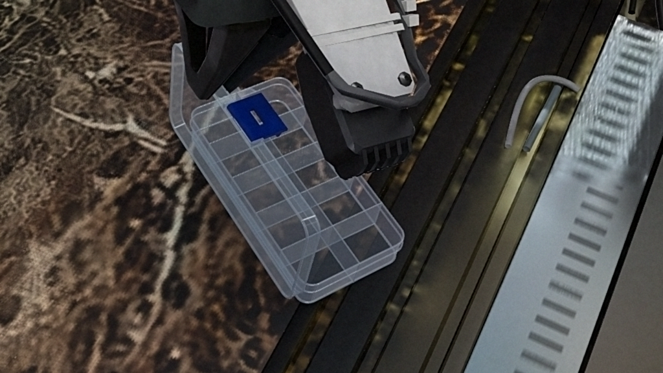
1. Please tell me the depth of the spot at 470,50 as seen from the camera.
around 58.4 centimetres
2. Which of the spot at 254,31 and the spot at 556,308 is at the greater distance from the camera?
the spot at 556,308
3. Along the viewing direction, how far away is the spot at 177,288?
around 47.4 centimetres
